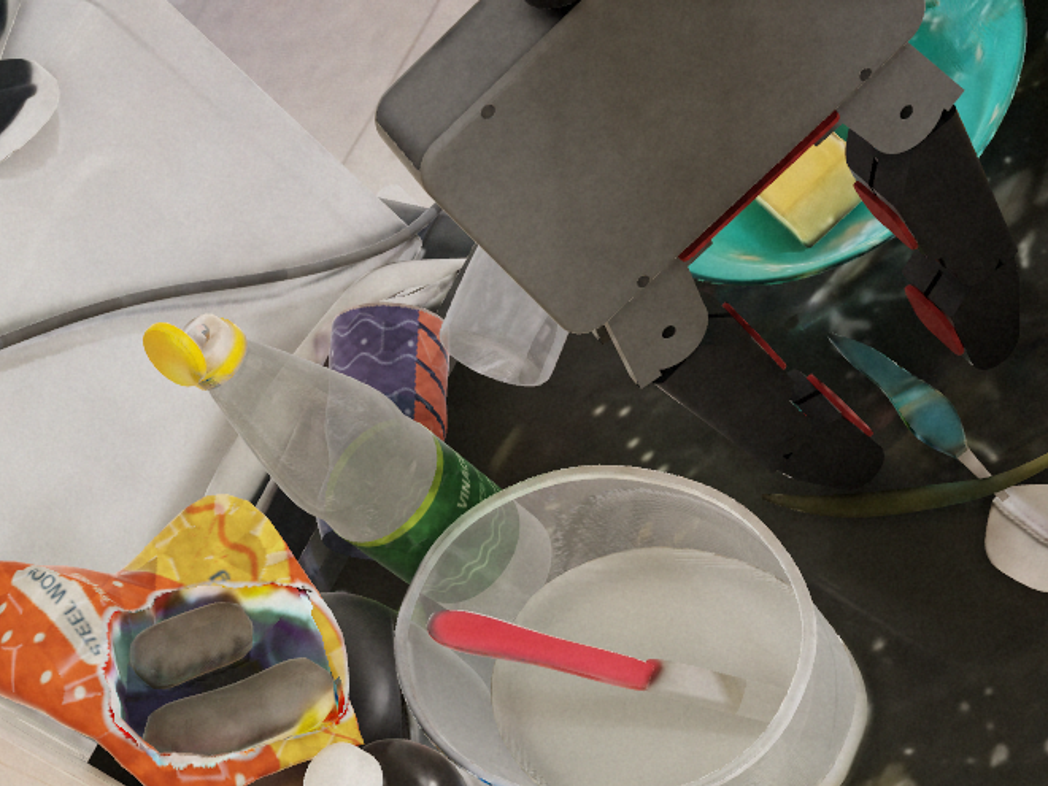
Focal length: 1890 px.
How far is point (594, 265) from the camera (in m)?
0.684
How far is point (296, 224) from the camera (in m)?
1.094
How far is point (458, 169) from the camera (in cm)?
63.1
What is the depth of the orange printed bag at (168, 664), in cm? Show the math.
Physical size ~ 14.7 cm
Opposite edges: (1, 695), (342, 634)
Apparent size = sqrt((342 - 1)**2 + (695 - 634)**2) = 346 px
Distance from the camera = focal length * physical size / apparent size = 1890 * 14.7 / 346 = 80.3 cm
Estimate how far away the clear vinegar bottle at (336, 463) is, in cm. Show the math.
Physical size ~ 6.3 cm
Opposite edges: (301, 509), (388, 398)
Apparent size = sqrt((388 - 301)**2 + (509 - 398)**2) = 141 px
Distance from the camera = focal length * physical size / apparent size = 1890 * 6.3 / 141 = 84.4 cm
